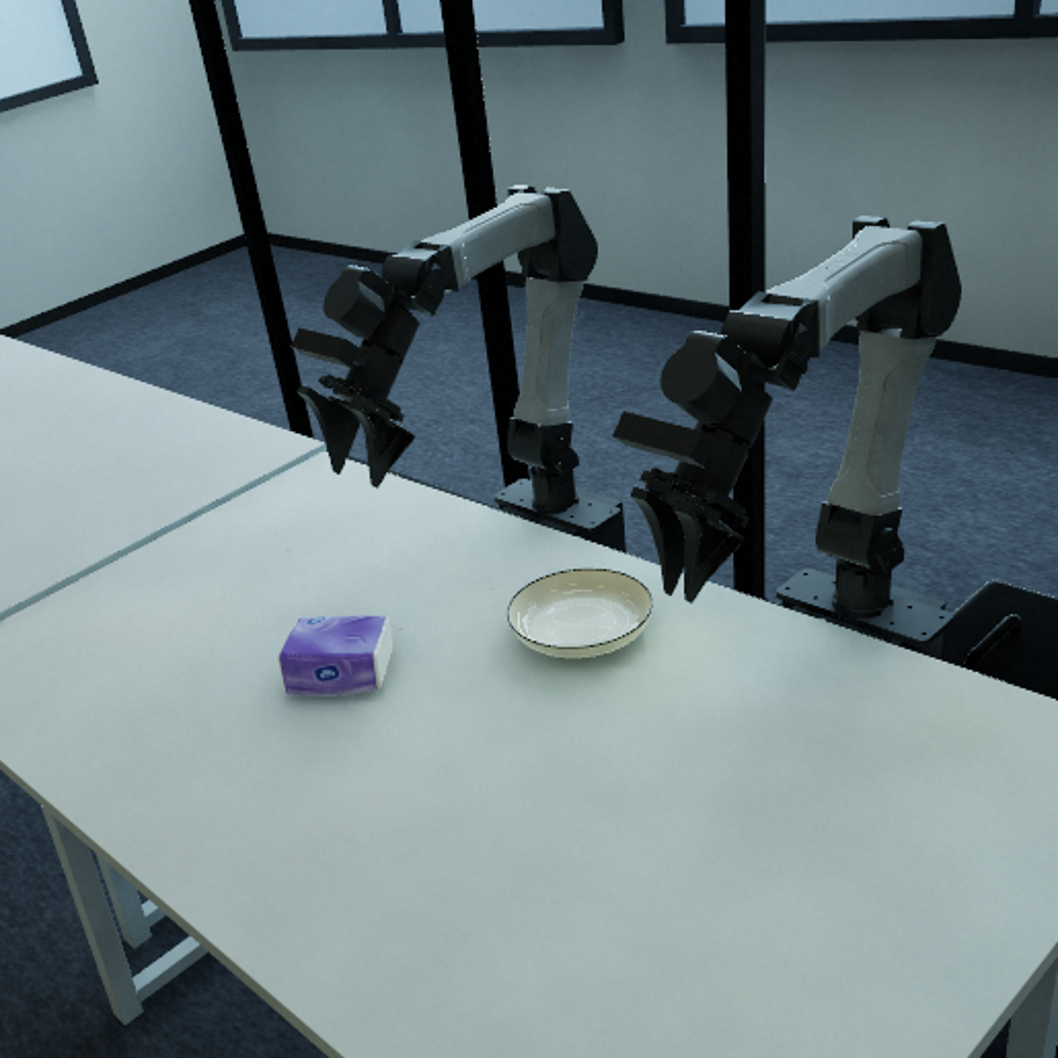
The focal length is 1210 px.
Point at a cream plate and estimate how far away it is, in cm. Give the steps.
Pixel: (547, 619)
Endpoints: (507, 613), (650, 613)
Apparent size = 650 - 507 = 143 px
Physical size: about 18.0 cm
Depth = focal length * physical size / apparent size = 1210 * 18.0 / 143 = 152.3 cm
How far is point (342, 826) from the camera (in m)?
1.309
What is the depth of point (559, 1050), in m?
1.029
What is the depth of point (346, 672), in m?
1.486
